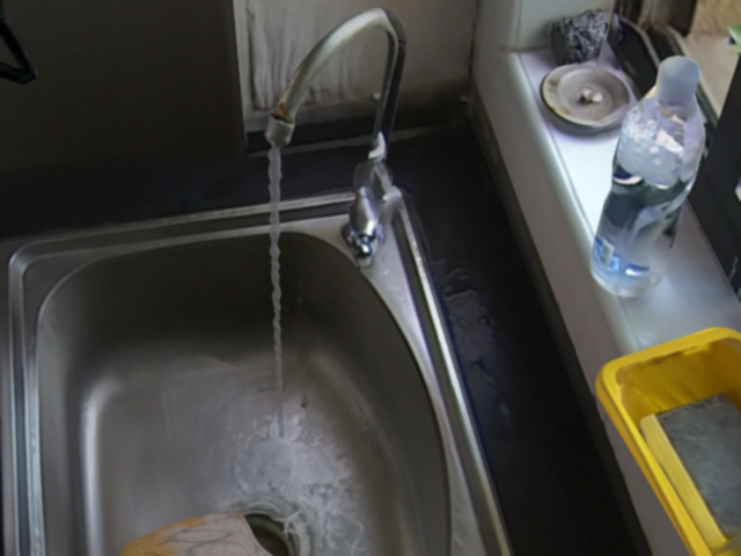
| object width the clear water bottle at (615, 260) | 2.2 inches |
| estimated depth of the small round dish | 46.8 inches |
